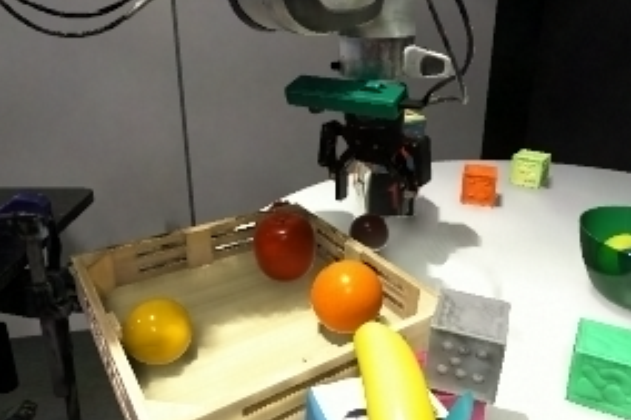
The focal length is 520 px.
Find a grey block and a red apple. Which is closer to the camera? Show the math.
Grey block: pixel (463, 354), depth ≈ 36.6 cm
Red apple: pixel (276, 252), depth ≈ 58.2 cm
Compare the depths: 36.6 < 58.2
Answer: grey block
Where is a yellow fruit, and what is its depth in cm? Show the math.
Location: (163, 325)
Endpoints: (156, 297), (156, 363)
Size in the image = 363 − 297 = 66 px
True size ≈ 5.7 cm
Depth = focal length × true size ÷ size in the image = 520 × 5.7 ÷ 66 = 44.9 cm
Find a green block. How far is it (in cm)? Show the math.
Location: (621, 370)
Endpoints: (599, 410), (618, 326)
Size in the image = √((618 − 599)² + (410 − 326)²) = 86 px
True size ≈ 7.4 cm
Depth = focal length × true size ÷ size in the image = 520 × 7.4 ÷ 86 = 44.7 cm
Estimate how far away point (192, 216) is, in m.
1.659
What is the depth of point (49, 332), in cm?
61.1
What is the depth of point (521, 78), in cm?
175.8
